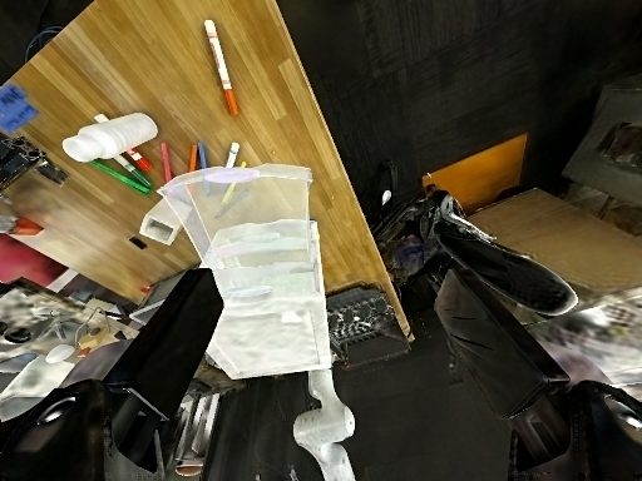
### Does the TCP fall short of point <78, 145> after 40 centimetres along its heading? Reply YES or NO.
NO.

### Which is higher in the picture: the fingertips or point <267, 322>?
The fingertips.

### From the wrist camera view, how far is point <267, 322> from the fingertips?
37.4 centimetres.

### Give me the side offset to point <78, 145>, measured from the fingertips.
Left: 35.4 centimetres.

